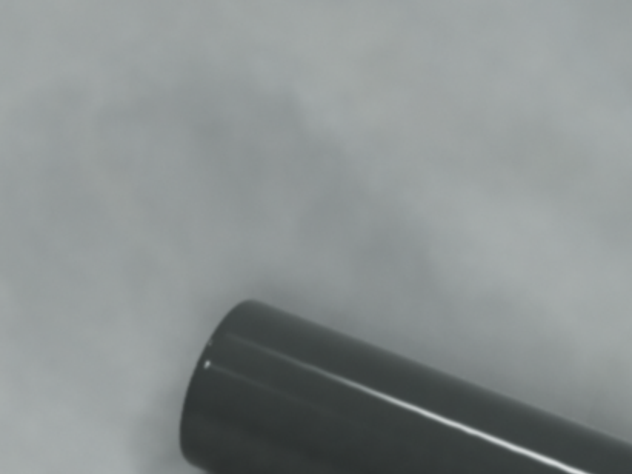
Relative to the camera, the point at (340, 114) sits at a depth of 33.1 centimetres.
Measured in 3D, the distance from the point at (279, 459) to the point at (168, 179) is 3.3 centimetres.
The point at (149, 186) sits 33.2 centimetres from the camera.
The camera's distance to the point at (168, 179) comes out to 33.2 centimetres.
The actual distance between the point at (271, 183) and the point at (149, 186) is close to 1.0 centimetres.
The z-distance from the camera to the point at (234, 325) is 31.3 centimetres.
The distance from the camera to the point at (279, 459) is 31.0 centimetres.
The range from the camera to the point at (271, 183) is 33.2 centimetres.
